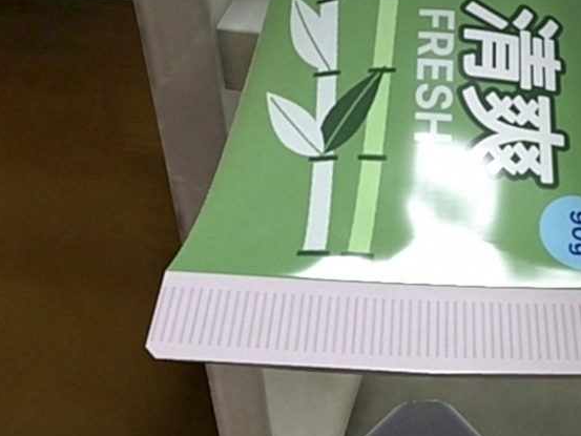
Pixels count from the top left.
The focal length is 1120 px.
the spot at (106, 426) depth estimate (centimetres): 33
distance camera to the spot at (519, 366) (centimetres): 11
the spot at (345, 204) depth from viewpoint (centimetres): 12
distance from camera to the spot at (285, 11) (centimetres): 14
